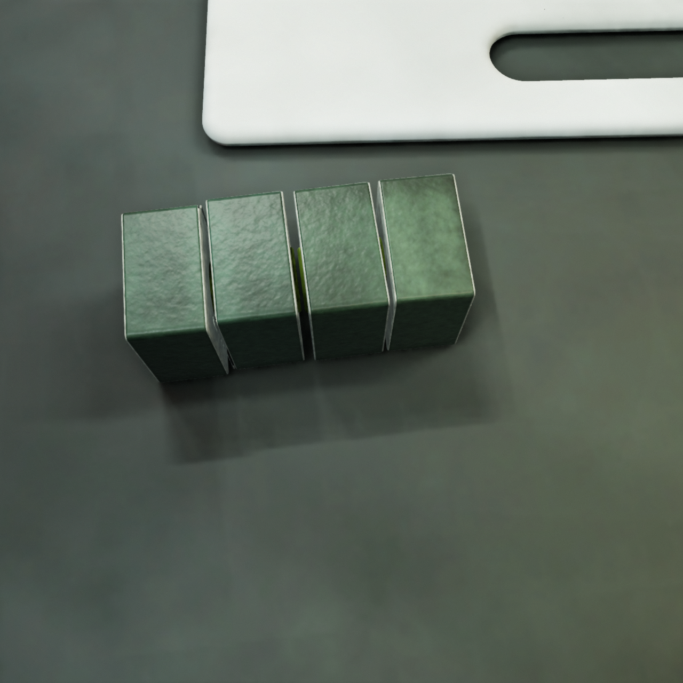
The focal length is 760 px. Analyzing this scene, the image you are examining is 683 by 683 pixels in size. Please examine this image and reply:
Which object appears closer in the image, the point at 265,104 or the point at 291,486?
the point at 291,486

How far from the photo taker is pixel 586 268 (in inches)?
9.31

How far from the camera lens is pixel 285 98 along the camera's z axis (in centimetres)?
24.7

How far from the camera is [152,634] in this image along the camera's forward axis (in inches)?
7.89

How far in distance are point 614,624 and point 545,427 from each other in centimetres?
5.5

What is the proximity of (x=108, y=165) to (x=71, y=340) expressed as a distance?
0.061 metres

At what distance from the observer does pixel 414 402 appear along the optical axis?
0.222 meters

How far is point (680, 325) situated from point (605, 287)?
0.024m

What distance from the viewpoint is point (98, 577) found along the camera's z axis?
0.205 meters

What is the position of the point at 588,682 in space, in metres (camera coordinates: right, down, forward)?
(0.064, 0.087, 0.196)

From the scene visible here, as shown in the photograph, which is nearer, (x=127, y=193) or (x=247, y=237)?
(x=247, y=237)

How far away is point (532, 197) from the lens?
0.245 metres

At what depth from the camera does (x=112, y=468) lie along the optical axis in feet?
0.707

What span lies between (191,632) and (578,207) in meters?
0.171

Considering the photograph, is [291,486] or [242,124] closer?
[291,486]

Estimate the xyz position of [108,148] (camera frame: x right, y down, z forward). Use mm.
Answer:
(-77, -64, 252)

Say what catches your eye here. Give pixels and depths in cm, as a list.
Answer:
- green sushi slice [248,232]: 19.8 cm

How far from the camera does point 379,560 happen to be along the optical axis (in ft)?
0.678
